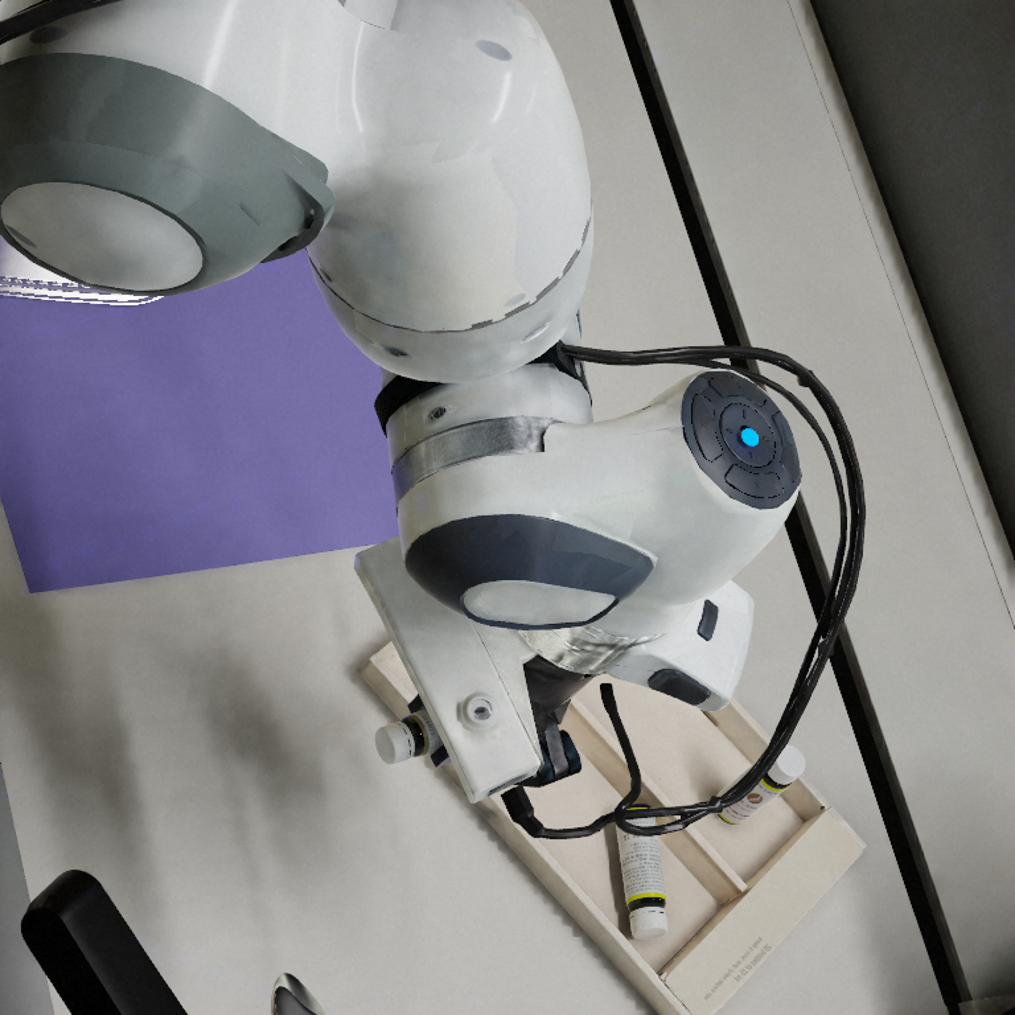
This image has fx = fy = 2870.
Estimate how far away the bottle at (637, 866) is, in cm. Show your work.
True size ~ 2.4 cm
Edges: (621, 869), (662, 864)
Size in the image = sqrt((662 - 621)**2 + (869 - 864)**2) = 41 px
Depth = focal length * true size / size in the image = 2870 * 2.4 / 41 = 168.0 cm
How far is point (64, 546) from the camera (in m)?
1.660
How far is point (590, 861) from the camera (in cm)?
170.9
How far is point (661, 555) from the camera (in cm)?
130.4
